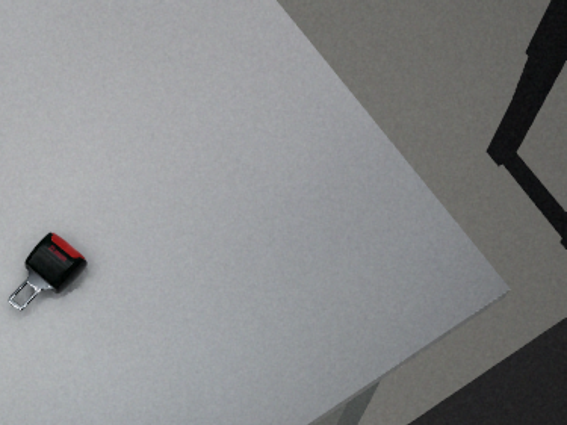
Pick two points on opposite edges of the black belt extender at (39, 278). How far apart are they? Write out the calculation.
True span ≈ 8.5 cm
Edges: (13, 305), (72, 246)
Apparent span = √((72 - 13)² + (305 - 246)²) = 83 px
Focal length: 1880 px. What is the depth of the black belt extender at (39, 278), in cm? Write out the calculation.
Distance = focal length × true span / apparent span = 1880 × 8.5 / 83 = 192.5 cm
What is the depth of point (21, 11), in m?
2.02
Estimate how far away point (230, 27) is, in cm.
201.1
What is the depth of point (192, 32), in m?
2.01
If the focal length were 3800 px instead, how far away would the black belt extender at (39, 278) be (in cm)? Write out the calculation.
Distance = focal length × true span / apparent span = 3800 × 8.5 / 83 = 389.2 cm
